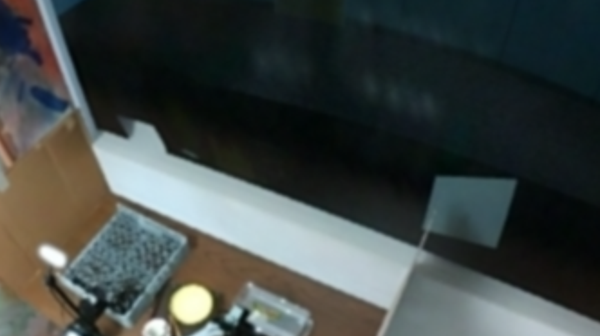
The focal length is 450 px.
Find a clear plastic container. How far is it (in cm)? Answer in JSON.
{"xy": [284, 326], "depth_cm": 191.9}
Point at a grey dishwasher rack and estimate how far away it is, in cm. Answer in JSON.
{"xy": [158, 237], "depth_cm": 221.9}
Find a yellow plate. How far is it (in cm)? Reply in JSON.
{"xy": [183, 302], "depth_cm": 200.4}
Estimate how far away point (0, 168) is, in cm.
172.9
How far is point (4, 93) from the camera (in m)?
1.590
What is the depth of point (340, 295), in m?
2.008
